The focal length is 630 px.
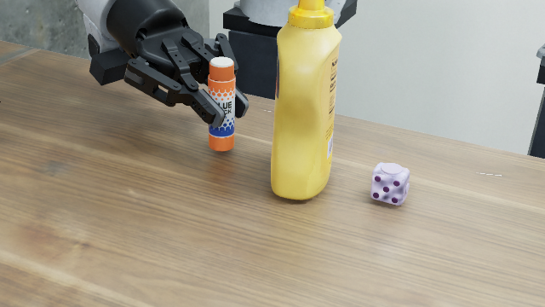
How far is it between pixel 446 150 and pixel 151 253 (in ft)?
1.16

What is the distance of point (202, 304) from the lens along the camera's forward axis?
474 millimetres

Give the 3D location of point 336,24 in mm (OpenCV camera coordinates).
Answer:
(109, -220, 1080)

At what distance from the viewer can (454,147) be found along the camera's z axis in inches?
28.05

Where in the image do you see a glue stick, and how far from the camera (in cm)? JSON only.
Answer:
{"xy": [220, 142], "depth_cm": 66.1}

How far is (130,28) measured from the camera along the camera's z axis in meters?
0.66

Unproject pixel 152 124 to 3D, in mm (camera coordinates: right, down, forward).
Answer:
(-140, -34, 738)

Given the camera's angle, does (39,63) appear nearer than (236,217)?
No

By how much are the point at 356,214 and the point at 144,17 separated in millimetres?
296

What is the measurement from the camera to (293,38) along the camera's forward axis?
55.1cm

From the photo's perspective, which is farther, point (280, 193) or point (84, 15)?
point (84, 15)

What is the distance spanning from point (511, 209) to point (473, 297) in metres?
0.14

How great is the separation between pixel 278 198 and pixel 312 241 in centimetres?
7.4

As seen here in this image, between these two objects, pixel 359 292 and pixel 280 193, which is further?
pixel 280 193

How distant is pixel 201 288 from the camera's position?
48.9cm

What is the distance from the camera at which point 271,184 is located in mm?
628

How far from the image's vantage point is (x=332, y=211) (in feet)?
1.94

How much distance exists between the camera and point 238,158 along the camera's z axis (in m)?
0.67

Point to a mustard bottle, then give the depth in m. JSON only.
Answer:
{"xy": [316, 84], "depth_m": 0.547}
